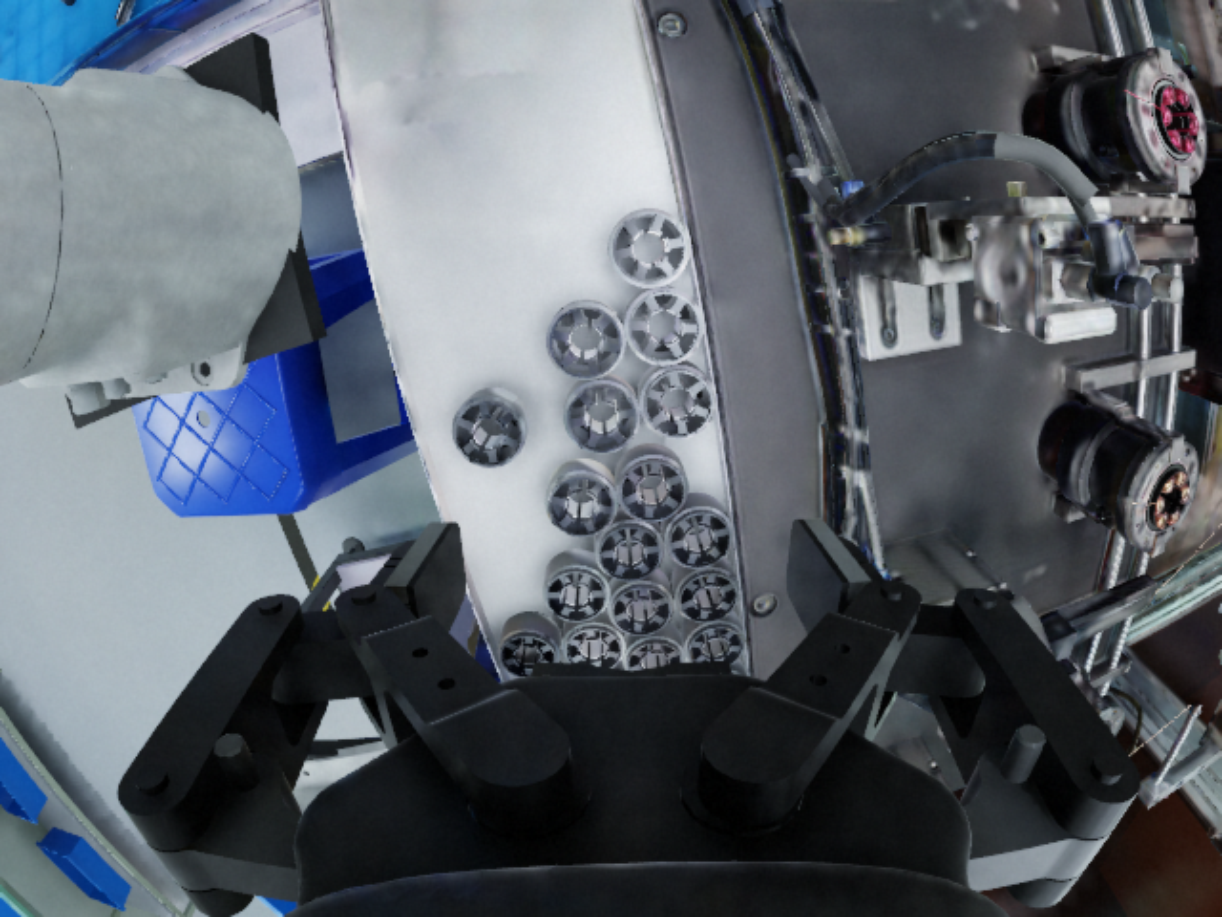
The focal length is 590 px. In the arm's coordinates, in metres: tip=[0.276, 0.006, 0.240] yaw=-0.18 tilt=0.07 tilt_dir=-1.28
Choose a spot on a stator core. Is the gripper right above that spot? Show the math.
Stator core: at (642, 535)
Spot straight below the gripper: (612, 403)
Error right in the picture ≈ 0.013 m
Error up in the picture ≈ -0.063 m
Picture right, in the arm's axes = (cos(yaw), sin(yaw)) = (cos(-0.18), sin(-0.18)) = (0.984, -0.179)
Picture up, in the arm's axes = (-sin(yaw), cos(yaw)) = (0.179, 0.984)
Move = error right × picture right + error up × picture up = 0.013 × (0.984, -0.179) + (-0.063) × (0.179, 0.984) = (0.002, -0.064) m
New position = tip + move = (0.276, 0.006) + (0.002, -0.064) = (0.278, -0.058) m
Length of the move = √(0.002² + (-0.064)²) = 0.064 m
Lined up (within 0.02 m)? 0.064 ≥ 0.02, so no
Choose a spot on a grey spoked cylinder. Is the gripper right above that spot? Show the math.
Grey spoked cylinder: at (659, 262)
Spot straight below the gripper: (612, 403)
Error right in the picture ≈ 0.021 m
Error up in the picture ≈ 0.070 m
Picture right, in the arm's axes = (cos(yaw), sin(yaw)) = (cos(-0.18), sin(-0.18)) = (0.984, -0.179)
Picture up, in the arm's axes = (-sin(yaw), cos(yaw)) = (0.179, 0.984)
Move = error right × picture right + error up × picture up = 0.021 × (0.984, -0.179) + 0.070 × (0.179, 0.984) = (0.033, 0.065) m
New position = tip + move = (0.276, 0.006) + (0.033, 0.065) = (0.309, 0.071) m
Length of the move = √(0.033² + 0.065²) = 0.073 m
Lined up (within 0.02 m)? 0.073 ≥ 0.02, so no
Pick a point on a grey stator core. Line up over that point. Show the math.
Grey stator core: at (562, 333)
Spot straight below the gripper: (612, 403)
Error right in the picture ≈ -0.022 m
Error up in the picture ≈ 0.039 m
Picture right, in the arm's axes = (cos(yaw), sin(yaw)) = (cos(-0.18), sin(-0.18)) = (0.984, -0.179)
Picture up, in the arm's axes = (-sin(yaw), cos(yaw)) = (0.179, 0.984)
Move = error right × picture right + error up × picture up = -0.022 × (0.984, -0.179) + 0.039 × (0.179, 0.984) = (-0.015, 0.042) m
New position = tip + move = (0.276, 0.006) + (-0.015, 0.042) = (0.261, 0.048) m
Length of the move = √((-0.015)² + 0.042²) = 0.045 m
Lined up already (within 0.02 m)? 0.045 ≥ 0.02, so no
